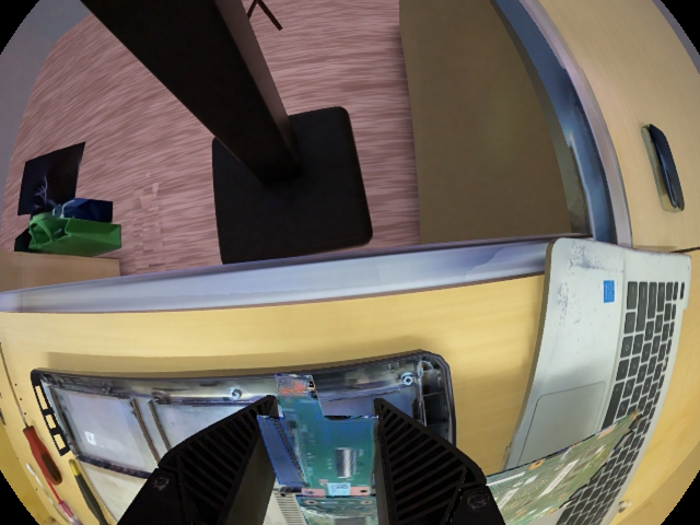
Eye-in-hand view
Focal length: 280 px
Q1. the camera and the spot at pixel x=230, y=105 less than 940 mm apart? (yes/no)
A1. yes

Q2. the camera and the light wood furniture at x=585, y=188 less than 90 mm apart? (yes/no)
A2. no

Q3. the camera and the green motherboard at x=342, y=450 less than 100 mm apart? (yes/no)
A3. yes

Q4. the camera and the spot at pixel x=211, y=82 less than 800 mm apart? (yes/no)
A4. yes

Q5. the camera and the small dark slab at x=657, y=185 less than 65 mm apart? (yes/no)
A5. no

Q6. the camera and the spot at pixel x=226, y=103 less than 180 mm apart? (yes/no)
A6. no

